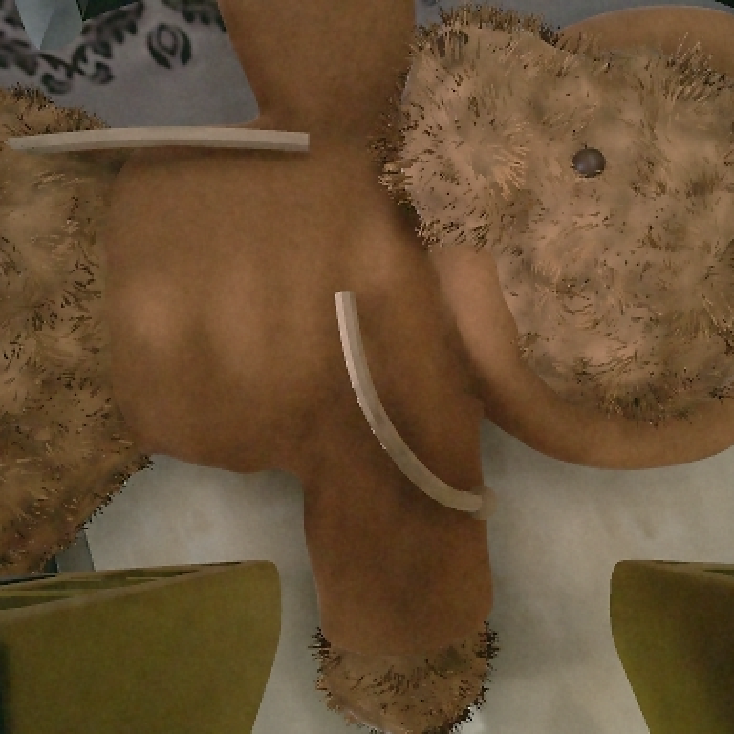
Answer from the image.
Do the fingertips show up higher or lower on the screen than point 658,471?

In the frame, the fingertips appear lower than point 658,471.

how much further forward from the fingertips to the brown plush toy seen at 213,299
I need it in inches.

The brown plush toy seen at 213,299 lies ahead of the gripper tips, along the gripper axis, by 0.8 inches.

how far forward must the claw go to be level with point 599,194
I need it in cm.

Only counting the approach direction, point 599,194 is forward of the fingertip plane by 0.9 centimeters.

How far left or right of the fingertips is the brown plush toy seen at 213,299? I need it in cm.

Laterally, the brown plush toy seen at 213,299 lies away from the gripper tips by 4.6 centimeters left.

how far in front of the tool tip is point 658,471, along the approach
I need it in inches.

For the fingertips to be even with point 658,471, the arm must advance 3.2 inches.

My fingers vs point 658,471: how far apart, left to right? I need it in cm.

Taken left-right from the claw, point 658,471 is located 7.2 centimeters right.

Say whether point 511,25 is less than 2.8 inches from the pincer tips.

No

